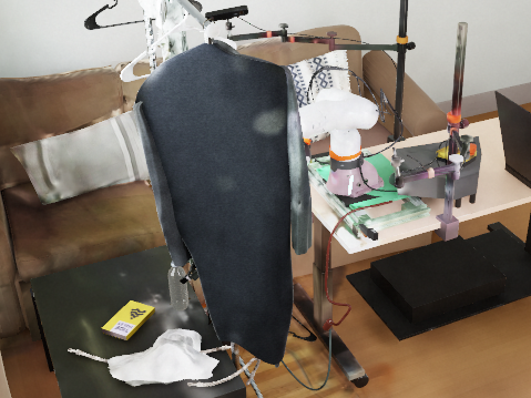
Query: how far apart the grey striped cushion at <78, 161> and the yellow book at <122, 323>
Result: approximately 1.04 m
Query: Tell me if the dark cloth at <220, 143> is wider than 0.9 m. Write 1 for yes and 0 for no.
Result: 0
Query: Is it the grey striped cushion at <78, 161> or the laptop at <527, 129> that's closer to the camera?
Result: the laptop
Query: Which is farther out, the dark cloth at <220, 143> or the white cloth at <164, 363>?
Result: the white cloth
